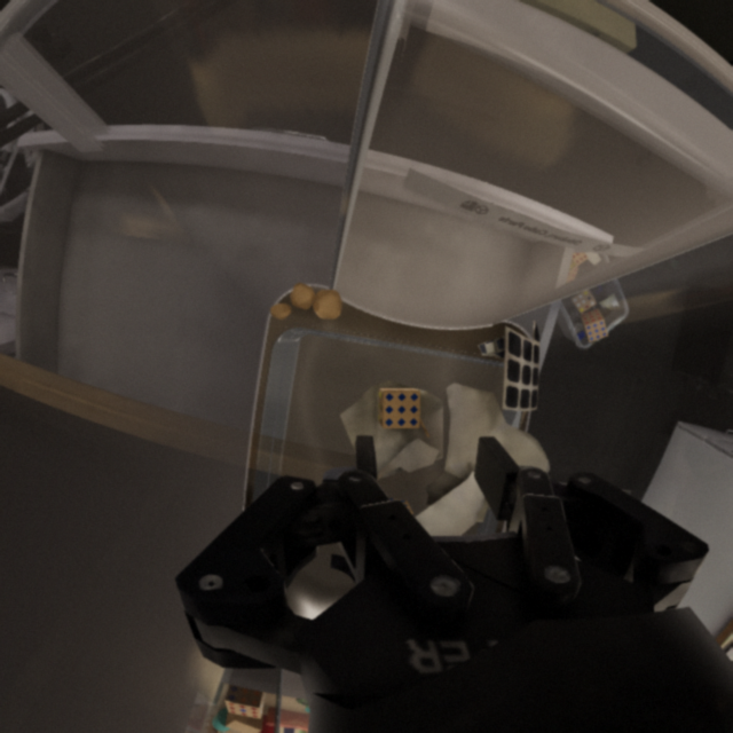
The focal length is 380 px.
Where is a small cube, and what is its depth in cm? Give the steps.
Pixel: (402, 406)
Edge pixels: (379, 408), (420, 408)
Span in pixels = 420 - 379 = 41 px
True span: about 3.1 cm
Depth = focal length * true span / span in pixels = 380 * 3.1 / 41 = 28.7 cm
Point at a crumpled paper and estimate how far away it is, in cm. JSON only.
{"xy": [417, 450], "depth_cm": 30.8}
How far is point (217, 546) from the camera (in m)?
0.078
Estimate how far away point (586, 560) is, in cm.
10.4
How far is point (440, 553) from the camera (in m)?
0.075
